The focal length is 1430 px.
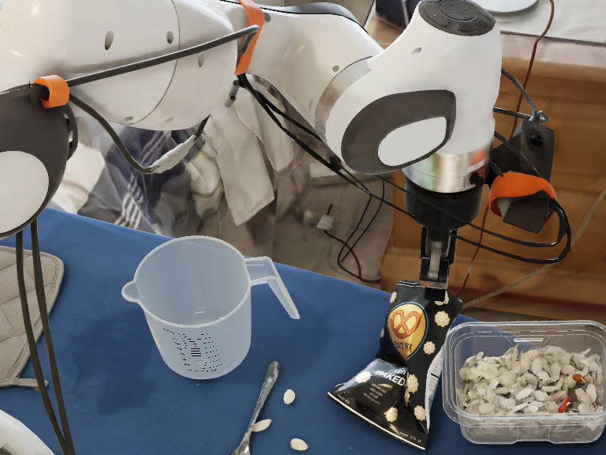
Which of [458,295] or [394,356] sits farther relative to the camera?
[458,295]

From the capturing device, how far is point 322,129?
1.25m

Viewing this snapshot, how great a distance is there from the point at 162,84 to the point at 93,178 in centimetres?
121.4

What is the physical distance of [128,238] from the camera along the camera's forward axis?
1793 millimetres

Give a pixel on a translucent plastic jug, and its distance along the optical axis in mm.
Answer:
(200, 315), 1683 mm

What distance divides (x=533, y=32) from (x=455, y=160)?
122.1 cm

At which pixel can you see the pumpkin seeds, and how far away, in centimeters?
(540,367), 154.5 centimeters

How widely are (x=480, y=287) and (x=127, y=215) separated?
2.834ft

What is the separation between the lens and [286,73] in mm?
1284

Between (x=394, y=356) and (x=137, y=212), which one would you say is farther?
(x=137, y=212)

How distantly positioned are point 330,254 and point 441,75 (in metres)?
1.84

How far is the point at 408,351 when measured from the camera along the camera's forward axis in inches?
60.07

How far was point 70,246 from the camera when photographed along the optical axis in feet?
5.88

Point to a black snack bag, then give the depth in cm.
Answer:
(408, 396), 152.0 cm

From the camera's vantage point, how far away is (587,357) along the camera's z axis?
1.56 meters

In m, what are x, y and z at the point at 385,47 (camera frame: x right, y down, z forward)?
(0.143, -0.313, 2.475)

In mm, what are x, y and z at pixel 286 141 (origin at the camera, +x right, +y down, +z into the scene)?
(-32, -161, 2687)

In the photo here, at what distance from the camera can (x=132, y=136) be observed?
2.33m

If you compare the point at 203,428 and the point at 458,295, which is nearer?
the point at 203,428

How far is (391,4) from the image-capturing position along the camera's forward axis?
2481 millimetres

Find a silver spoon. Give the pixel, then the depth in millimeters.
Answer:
(267, 385), 1603 millimeters
